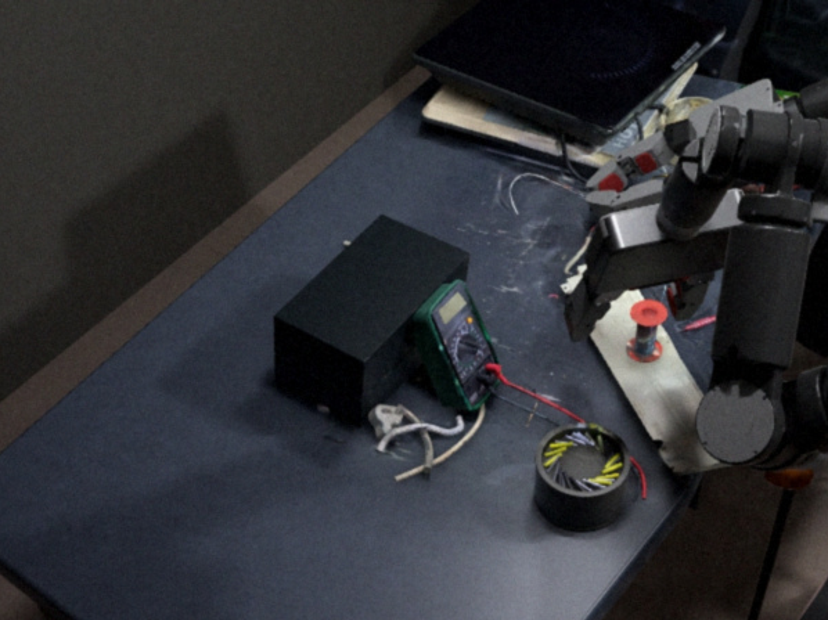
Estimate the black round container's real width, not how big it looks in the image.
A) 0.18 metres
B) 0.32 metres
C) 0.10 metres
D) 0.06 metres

C) 0.10 metres

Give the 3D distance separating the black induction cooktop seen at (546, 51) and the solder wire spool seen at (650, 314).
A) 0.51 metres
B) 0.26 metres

A) 0.51 metres

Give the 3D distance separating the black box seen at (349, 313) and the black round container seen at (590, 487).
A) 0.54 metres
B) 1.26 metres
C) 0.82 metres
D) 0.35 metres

D) 0.35 metres

